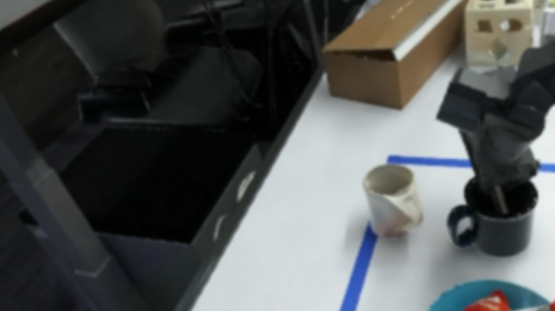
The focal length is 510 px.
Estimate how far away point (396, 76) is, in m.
1.092
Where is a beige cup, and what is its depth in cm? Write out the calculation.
Pixel: (394, 214)
Edge pixels: (386, 164), (400, 237)
Span in the image = √((400 − 386)² + (237 − 164)²) = 74 px
Real span ≈ 12.1 cm
Depth = focal length × real span ÷ span in the image = 510 × 12.1 ÷ 74 = 83.4 cm
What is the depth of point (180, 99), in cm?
174.2
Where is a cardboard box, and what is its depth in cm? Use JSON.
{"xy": [386, 55], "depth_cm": 134.6}
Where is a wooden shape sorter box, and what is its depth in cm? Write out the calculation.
Pixel: (478, 43)
Edge pixels: (466, 25), (534, 25)
Span in the image = 534 − 466 = 68 px
Real span ≈ 14.4 cm
Depth = focal length × real span ÷ span in the image = 510 × 14.4 ÷ 68 = 108.0 cm
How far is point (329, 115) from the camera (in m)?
1.184
